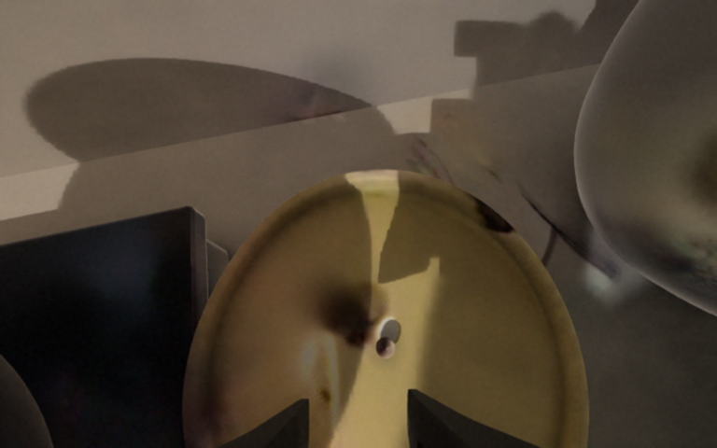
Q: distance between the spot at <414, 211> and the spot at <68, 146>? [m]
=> Straight line: 0.357 meters.
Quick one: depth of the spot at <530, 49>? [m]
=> Roughly 0.311 meters from the viewpoint.
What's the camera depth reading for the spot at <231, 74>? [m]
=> 0.258 meters from the camera.
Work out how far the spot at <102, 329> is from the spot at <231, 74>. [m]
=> My estimate is 0.222 meters.
